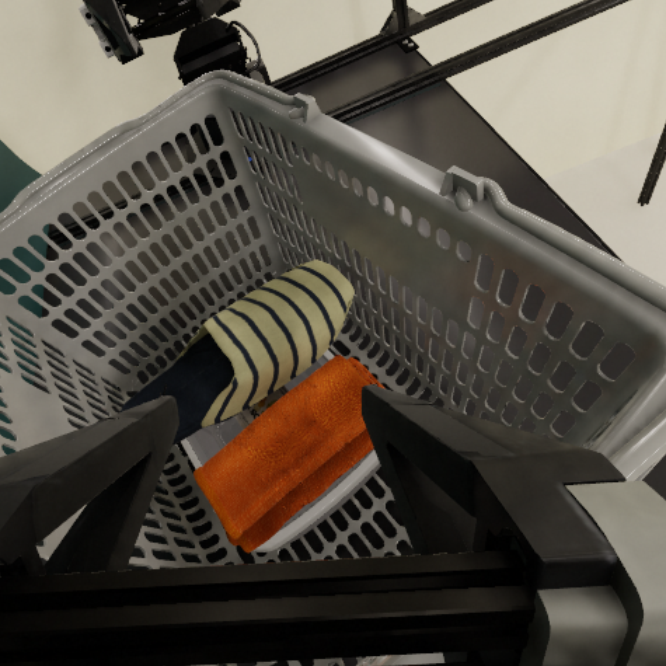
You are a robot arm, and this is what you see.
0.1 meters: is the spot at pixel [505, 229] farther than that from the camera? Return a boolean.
True
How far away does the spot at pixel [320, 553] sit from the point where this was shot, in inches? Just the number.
16.8
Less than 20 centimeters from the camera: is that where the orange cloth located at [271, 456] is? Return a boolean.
False
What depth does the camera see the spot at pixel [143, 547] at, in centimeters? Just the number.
35.3
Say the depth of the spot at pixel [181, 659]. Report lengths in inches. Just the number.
2.9
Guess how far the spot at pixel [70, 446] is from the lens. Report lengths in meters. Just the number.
0.104
